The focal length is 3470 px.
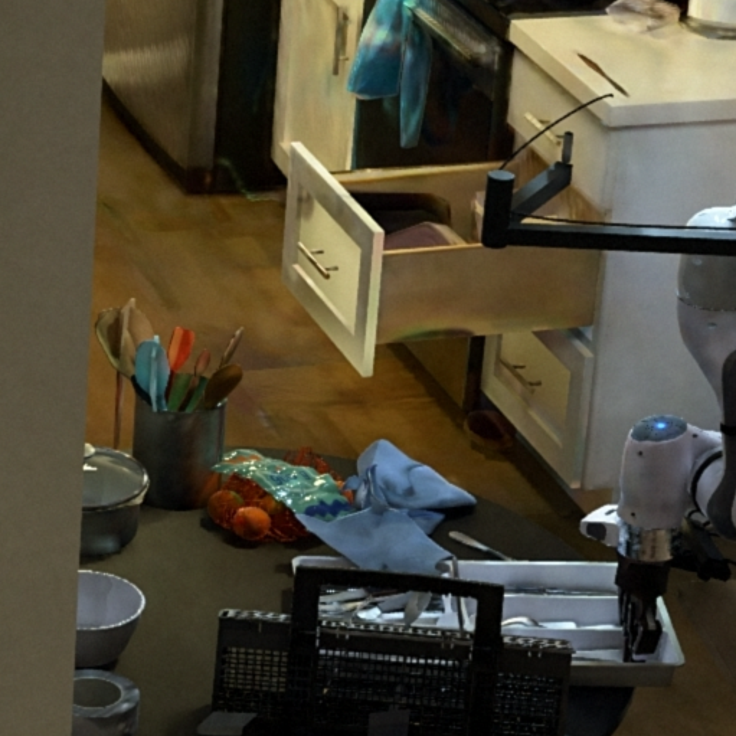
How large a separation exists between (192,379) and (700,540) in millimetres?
852

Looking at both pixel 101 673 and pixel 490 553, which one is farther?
pixel 490 553

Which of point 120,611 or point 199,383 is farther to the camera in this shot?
point 199,383

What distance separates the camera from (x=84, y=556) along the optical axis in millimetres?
4817

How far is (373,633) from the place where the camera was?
14.358ft

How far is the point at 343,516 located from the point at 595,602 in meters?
0.41

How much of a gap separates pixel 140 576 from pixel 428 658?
51.2 cm

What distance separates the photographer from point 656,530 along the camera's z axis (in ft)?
14.73

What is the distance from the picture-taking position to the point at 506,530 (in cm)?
500.5

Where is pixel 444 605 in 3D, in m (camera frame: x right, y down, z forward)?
(0.104, 0.322, 4.709)

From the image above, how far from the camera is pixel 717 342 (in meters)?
4.38

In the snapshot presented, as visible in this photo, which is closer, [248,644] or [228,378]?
[248,644]

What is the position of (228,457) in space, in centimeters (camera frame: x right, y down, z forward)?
(-20.2, 12.9, 501.4)

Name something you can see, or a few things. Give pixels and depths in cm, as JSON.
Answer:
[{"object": "light blue towel", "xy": [389, 526], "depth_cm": 483.4}, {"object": "blue spoon", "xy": [141, 363], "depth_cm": 486.5}]

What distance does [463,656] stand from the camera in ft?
14.39

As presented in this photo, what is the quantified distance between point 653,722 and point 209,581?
143.6 cm

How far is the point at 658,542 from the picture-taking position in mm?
4498

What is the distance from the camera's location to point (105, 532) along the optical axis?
15.779 ft
